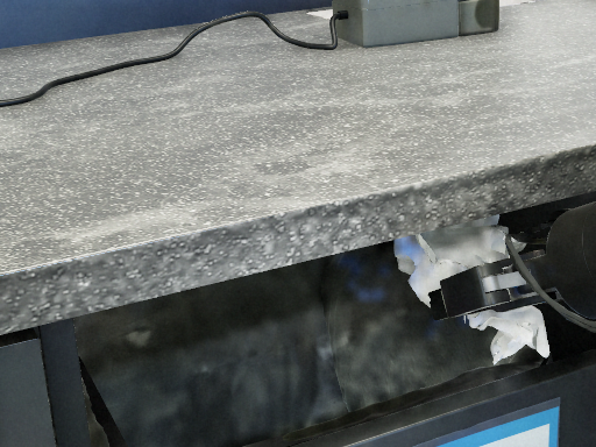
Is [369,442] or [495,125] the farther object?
[495,125]

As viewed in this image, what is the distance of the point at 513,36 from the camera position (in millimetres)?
1013

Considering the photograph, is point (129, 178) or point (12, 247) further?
point (129, 178)

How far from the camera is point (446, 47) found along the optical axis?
3.213 ft

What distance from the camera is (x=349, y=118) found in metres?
0.750

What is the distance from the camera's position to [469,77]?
0.855 metres

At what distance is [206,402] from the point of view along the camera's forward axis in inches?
41.50

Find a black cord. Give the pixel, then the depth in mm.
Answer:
(15, 101), 832 mm

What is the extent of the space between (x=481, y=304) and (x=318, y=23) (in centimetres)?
57.4

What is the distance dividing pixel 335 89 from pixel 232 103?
0.091 meters

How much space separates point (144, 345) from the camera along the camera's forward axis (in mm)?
1014

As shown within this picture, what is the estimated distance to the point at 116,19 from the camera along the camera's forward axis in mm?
1129

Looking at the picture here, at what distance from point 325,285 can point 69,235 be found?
560 mm

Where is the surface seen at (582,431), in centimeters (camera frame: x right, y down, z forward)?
(21.8, 15.9, 76.3)

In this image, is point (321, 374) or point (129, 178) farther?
point (321, 374)

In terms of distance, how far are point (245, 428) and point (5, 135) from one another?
18.24 inches

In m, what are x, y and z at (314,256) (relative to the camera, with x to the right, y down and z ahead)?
(0.010, 0.020, 0.587)

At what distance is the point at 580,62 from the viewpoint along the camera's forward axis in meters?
0.890
